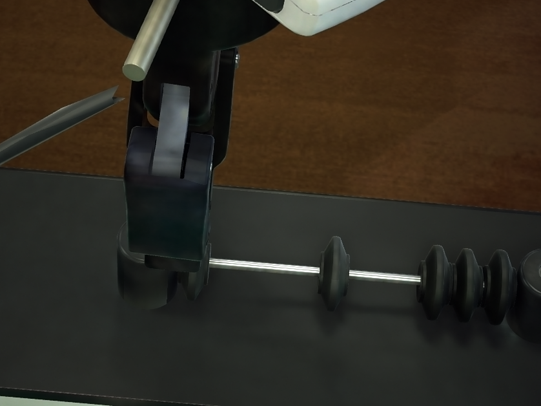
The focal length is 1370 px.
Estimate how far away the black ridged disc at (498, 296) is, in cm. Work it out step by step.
Actual span: about 3.1 cm
Edge pixels: (497, 325), (501, 249)
Apparent span = sqrt((501 - 497)^2 + (325 - 249)^2) = 76 px
Depth = focal length * actual span / apparent span = 1370 * 3.1 / 76 = 55.9 cm
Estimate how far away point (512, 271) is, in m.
0.564
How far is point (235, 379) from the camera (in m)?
0.562
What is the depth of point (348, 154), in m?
1.771
